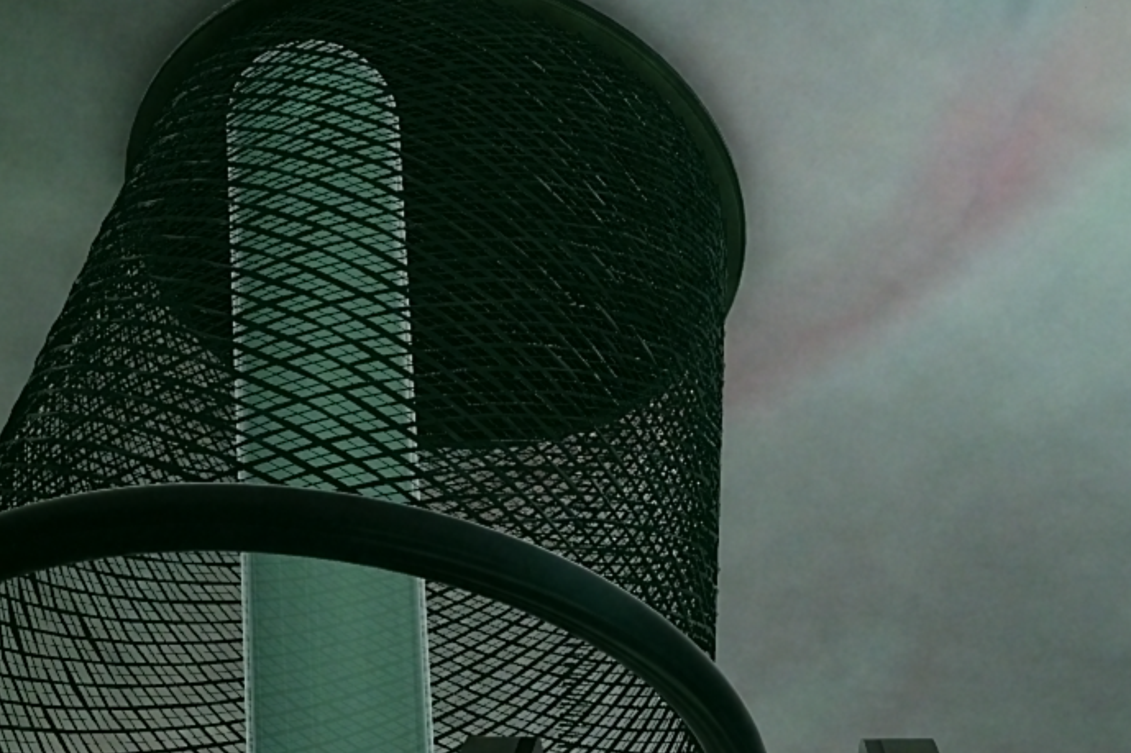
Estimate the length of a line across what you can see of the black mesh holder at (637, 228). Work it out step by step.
True size ≈ 7.3 cm
Opposite edges: (13, 406), (722, 406)
Size in the image = 722 − 13 = 709 px
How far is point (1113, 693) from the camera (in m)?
0.307
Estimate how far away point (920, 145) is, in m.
0.216
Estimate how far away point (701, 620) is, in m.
0.162
